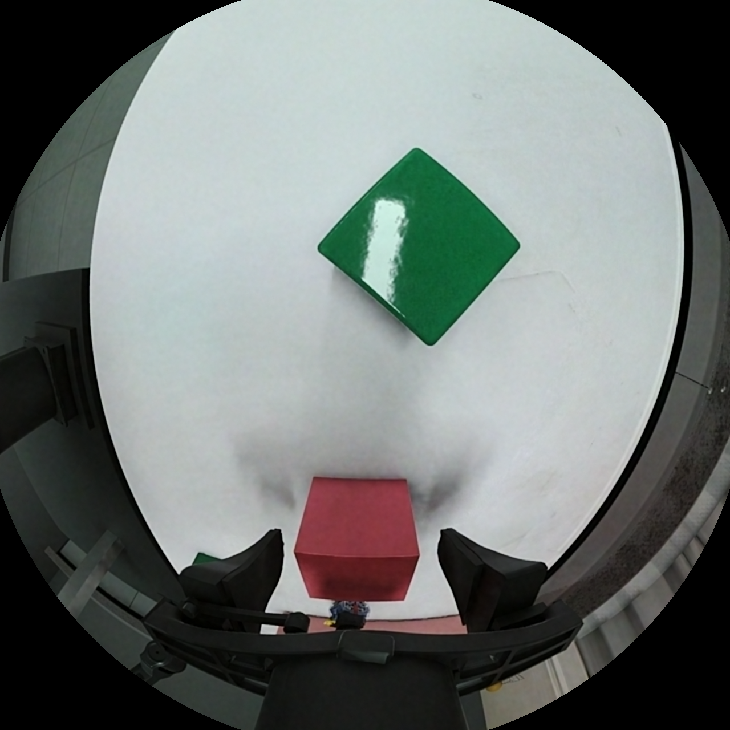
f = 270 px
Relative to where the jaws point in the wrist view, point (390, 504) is 0.03 m up.
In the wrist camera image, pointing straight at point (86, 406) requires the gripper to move up.
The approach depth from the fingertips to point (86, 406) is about 0.02 m.
